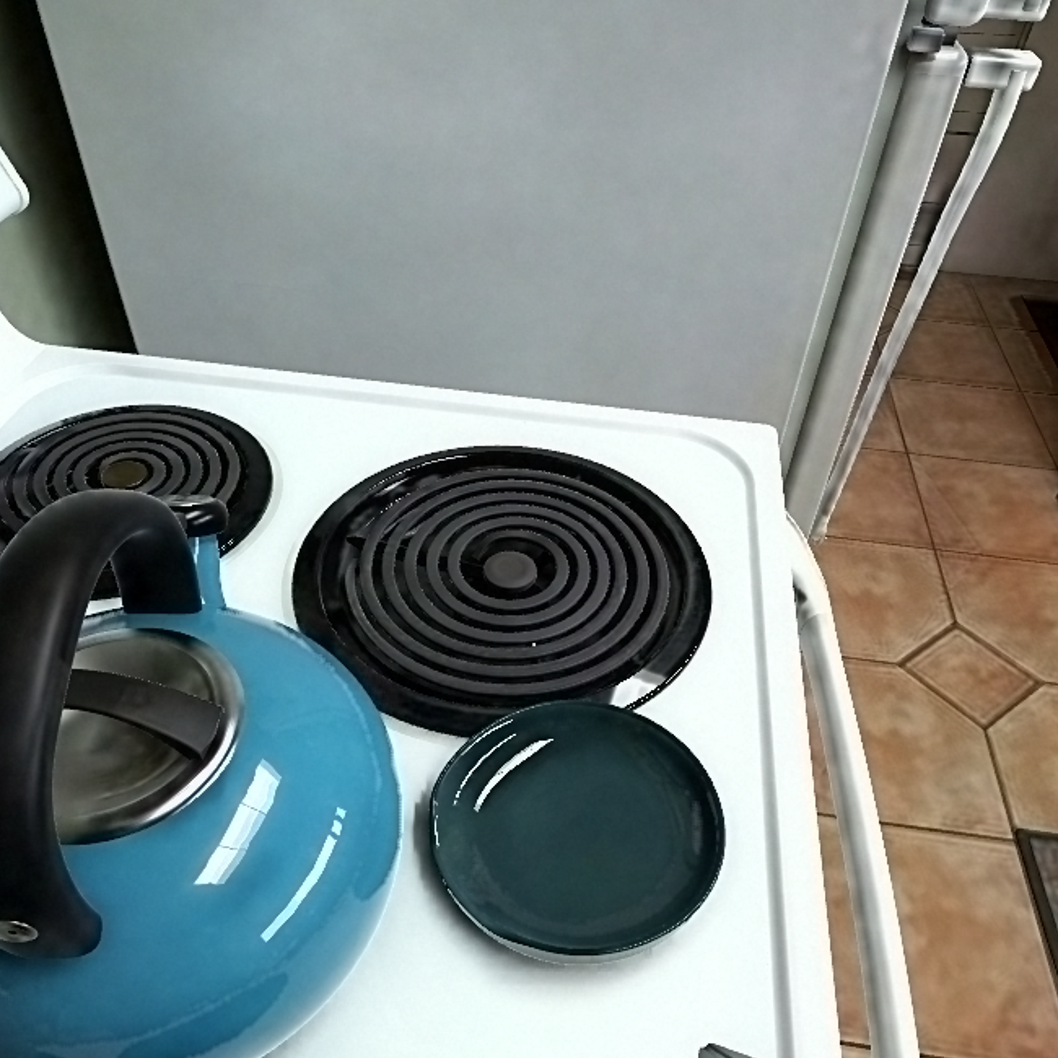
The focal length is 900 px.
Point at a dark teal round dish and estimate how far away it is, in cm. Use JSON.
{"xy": [537, 847], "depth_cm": 40.7}
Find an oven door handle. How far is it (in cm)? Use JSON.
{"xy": [811, 619], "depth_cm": 60.5}
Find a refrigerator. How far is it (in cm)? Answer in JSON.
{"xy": [832, 389], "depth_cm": 86.2}
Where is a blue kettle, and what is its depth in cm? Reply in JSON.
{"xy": [297, 884], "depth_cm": 30.6}
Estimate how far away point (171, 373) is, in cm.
67.8
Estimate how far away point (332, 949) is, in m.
0.319
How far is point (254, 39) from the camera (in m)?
0.728
